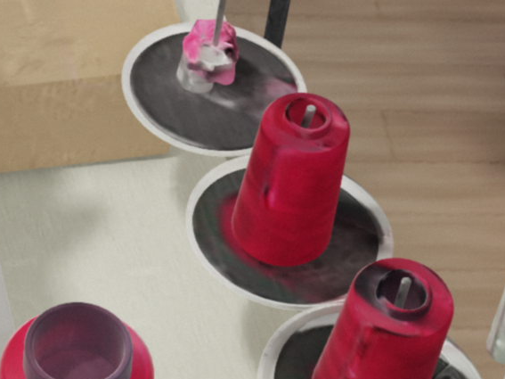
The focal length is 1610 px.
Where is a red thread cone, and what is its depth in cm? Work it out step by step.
Pixel: (273, 187)
Endpoints: (246, 167), (339, 191)
Size in pixels = √((339 − 246)² + (191 − 167)²) = 96 px
True size ≈ 5.7 cm
Distance = focal length × true size / size in pixels = 1610 × 5.7 / 96 = 95.6 cm
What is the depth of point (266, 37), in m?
1.828
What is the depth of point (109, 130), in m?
1.178
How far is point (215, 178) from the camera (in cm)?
104.1
